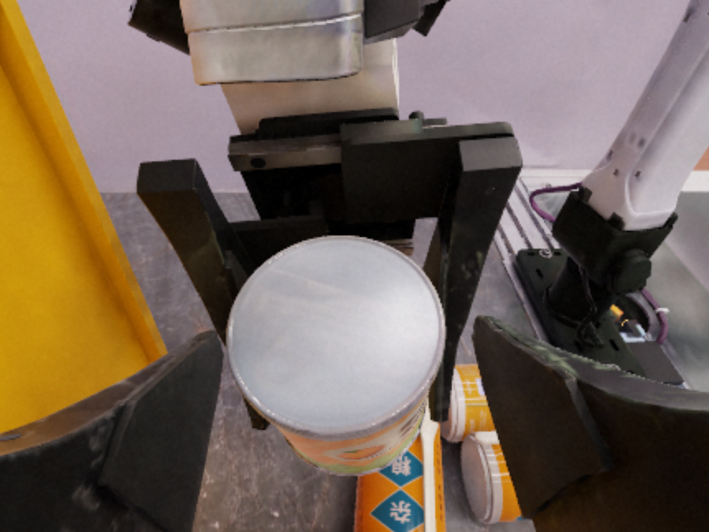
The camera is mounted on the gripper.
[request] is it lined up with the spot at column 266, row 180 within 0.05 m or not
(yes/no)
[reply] Yes
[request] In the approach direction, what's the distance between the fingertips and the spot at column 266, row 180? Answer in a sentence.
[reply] The remaining forward travel before the fingers are even with the spot at column 266, row 180 is 0.081 m.
